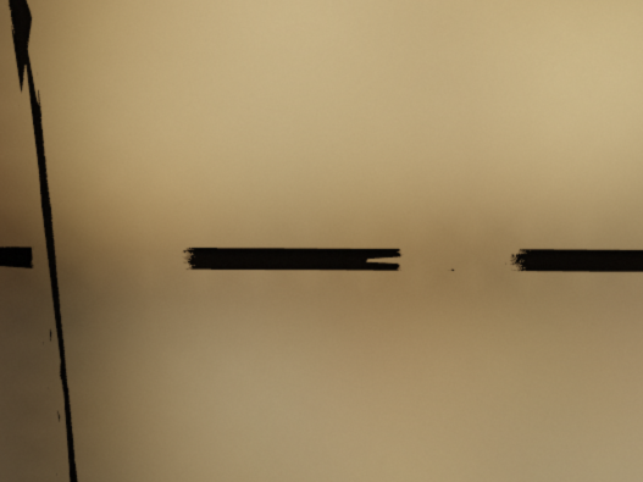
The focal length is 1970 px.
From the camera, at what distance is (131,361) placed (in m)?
1.190

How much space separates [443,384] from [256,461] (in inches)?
5.01

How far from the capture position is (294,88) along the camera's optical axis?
1109 millimetres

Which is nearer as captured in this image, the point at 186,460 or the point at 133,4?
the point at 133,4

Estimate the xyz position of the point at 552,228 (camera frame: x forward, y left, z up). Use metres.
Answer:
(1.131, -0.132, 0.007)

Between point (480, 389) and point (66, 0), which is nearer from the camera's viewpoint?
point (66, 0)

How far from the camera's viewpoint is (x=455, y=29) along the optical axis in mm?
1087

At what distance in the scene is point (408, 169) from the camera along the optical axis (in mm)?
1123

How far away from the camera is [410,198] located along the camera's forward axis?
3.709 feet

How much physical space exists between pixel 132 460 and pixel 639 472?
31.0 centimetres

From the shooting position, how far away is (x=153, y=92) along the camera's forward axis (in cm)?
111.7

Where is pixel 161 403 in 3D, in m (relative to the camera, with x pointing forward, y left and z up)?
(1.200, 0.097, -0.099)

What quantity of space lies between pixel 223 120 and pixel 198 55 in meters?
0.041

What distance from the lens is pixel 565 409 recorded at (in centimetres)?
117.8

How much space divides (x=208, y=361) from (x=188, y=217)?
0.094m

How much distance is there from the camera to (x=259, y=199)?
1.139 m

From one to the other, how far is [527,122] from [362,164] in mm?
96

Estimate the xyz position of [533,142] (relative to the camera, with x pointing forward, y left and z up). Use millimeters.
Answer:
(1110, -119, 56)

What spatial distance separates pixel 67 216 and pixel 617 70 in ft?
1.078

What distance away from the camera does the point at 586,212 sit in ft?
3.690

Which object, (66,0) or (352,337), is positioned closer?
(66,0)
